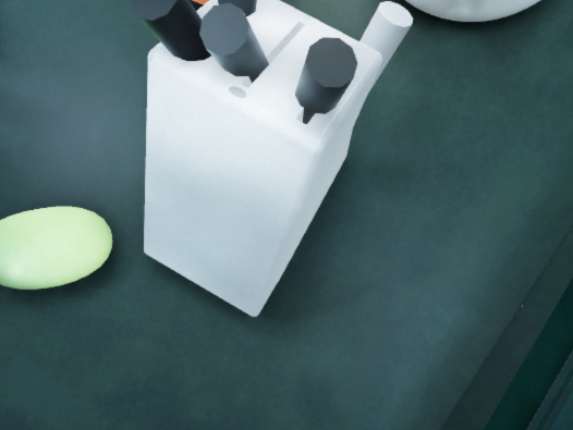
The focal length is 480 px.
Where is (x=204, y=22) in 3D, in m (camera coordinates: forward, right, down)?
(0.143, -0.024, -0.057)

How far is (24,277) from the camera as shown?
0.878ft

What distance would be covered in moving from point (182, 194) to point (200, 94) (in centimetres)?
5.9

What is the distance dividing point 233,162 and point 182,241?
0.075 meters

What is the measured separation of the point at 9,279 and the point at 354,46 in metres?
0.226

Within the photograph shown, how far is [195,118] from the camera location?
17.0cm

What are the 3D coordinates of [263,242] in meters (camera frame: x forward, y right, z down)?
(0.206, -0.010, 0.012)

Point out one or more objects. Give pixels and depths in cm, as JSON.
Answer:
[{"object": "white knife block", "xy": [236, 212], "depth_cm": 19.9}]

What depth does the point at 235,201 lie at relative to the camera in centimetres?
19.4

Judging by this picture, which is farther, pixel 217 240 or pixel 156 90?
pixel 217 240

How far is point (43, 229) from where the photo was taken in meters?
0.266

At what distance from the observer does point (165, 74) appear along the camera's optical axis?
0.162 m

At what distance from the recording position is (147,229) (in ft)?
0.806

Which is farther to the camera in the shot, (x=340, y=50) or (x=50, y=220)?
(x=50, y=220)

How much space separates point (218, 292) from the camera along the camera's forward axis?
0.853 feet

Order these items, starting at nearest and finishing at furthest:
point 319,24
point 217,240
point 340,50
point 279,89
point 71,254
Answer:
point 340,50 → point 279,89 → point 319,24 → point 217,240 → point 71,254

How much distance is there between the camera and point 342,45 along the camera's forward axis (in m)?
0.141

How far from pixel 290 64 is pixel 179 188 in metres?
0.072
